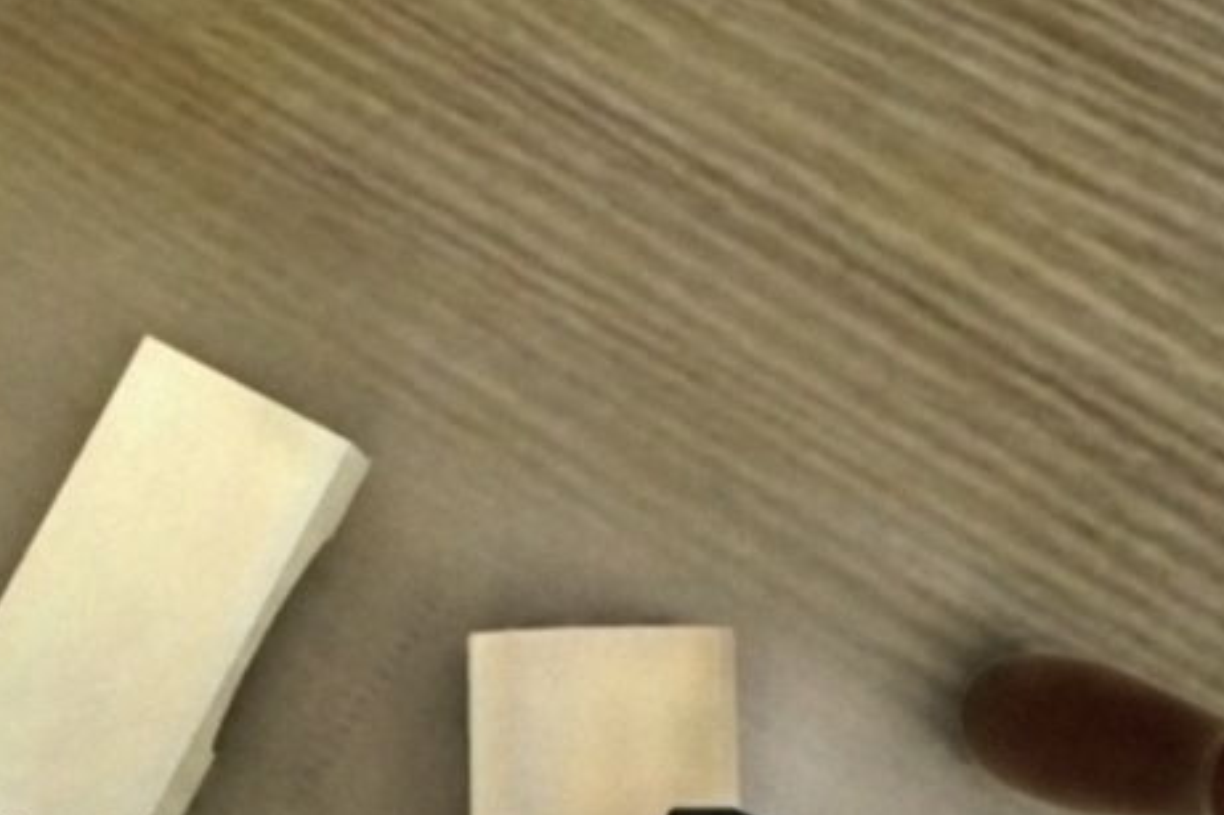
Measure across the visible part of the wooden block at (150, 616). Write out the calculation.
True span ~ 3.0 cm
Opposite edges: (27, 549), (244, 668)
Apparent span = sqrt((244 - 27)**2 + (668 - 549)**2) = 247 px
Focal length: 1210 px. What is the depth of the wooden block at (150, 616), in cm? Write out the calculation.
Distance from the camera = focal length * true span / apparent span = 1210 * 3.0 / 247 = 14.7 cm
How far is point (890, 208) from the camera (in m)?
0.18
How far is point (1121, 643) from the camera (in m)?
0.17
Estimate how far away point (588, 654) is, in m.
0.14
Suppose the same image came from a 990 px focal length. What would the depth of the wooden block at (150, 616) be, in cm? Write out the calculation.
Distance from the camera = focal length * true span / apparent span = 990 * 3.0 / 247 = 12.0 cm
